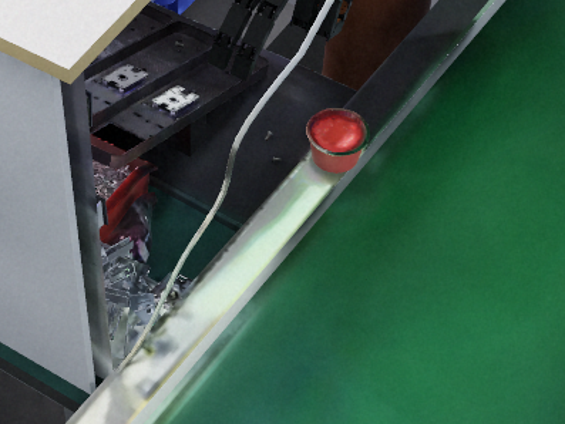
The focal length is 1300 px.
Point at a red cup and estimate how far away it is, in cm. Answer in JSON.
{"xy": [345, 128], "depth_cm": 153.5}
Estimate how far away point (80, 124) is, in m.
1.082
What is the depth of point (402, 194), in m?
1.559
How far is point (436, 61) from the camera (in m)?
1.648
